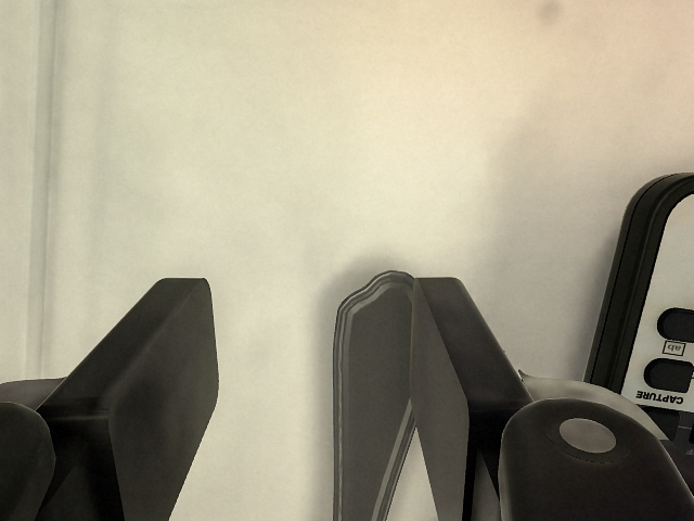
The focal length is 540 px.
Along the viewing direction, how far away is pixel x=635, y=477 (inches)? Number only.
1.4
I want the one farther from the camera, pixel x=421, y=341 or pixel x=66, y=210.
pixel x=66, y=210
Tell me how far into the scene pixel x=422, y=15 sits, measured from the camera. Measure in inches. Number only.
4.1
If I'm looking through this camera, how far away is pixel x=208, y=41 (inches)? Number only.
4.2
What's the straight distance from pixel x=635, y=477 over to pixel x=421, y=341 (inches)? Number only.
1.6
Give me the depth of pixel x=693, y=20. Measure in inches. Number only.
4.1
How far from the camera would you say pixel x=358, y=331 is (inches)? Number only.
4.3
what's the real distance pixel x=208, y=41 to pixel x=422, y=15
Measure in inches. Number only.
1.7
